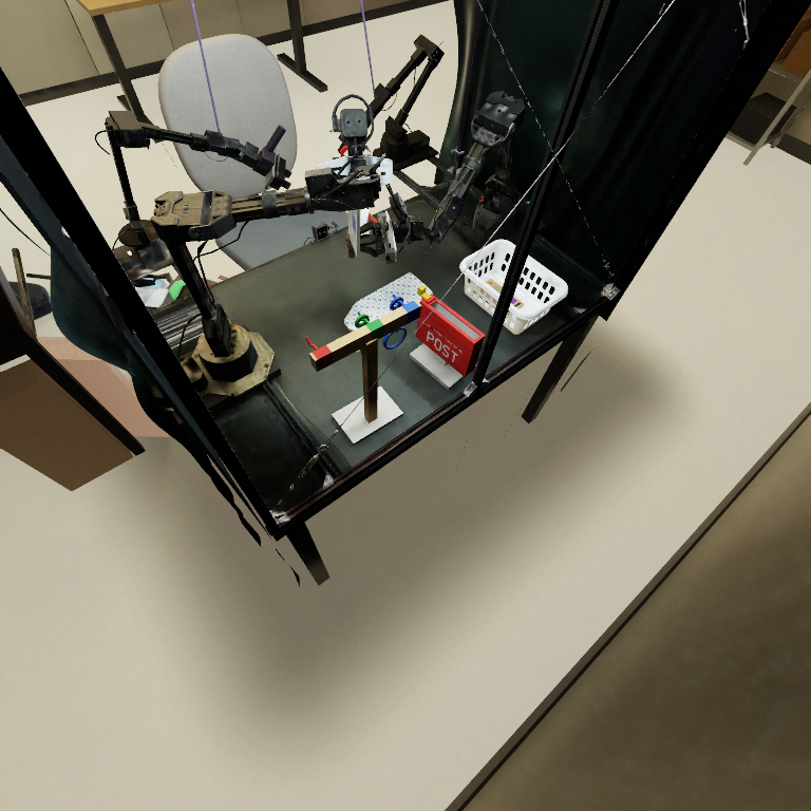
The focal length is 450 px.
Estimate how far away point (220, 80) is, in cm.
148.1
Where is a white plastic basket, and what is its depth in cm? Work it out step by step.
Location: (515, 325)
Edge pixels: (508, 329), (550, 271)
Apparent size = √((550 − 508)² + (329 − 271)²) = 72 px
Physical size ≈ 20.1 cm
Distance = focal length × physical size / apparent size = 450 × 20.1 / 72 = 125.6 cm
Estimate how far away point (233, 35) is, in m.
1.444
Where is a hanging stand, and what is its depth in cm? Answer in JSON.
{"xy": [372, 416], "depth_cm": 109.9}
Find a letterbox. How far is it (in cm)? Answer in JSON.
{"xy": [450, 337], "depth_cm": 110.5}
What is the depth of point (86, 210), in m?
0.322
